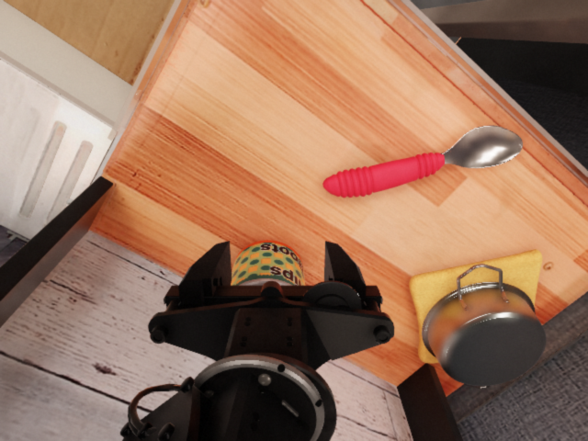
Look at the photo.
Who's farther from the camera here, the yellow towel @ (x=514, y=273) or the spoon @ (x=481, y=138)?
=> The yellow towel is more distant.
If I'm looking through this camera, how far away is the metal pot @ (x=465, y=340)? Round it.
=> Looks like 30 centimetres.
Which one is more distant from the lens: the spot at pixel (x=231, y=311) or the spot at pixel (x=531, y=58)?
=> The spot at pixel (x=531, y=58), by depth.
